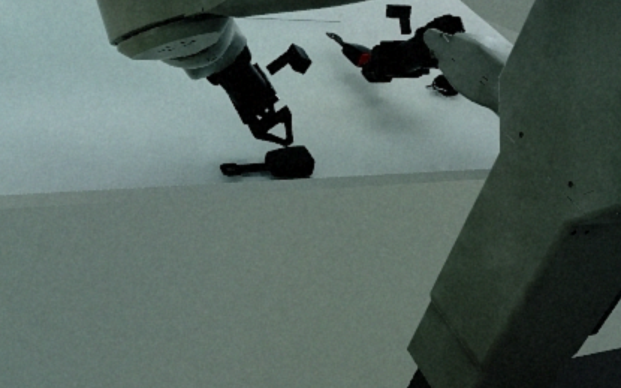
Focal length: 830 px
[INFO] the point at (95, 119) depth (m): 1.37
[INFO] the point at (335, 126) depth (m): 1.57
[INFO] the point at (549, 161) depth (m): 1.04
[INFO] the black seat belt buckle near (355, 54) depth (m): 1.69
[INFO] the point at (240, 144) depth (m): 1.43
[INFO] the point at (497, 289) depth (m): 1.13
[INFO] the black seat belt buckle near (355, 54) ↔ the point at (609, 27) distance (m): 0.78
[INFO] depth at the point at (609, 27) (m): 0.95
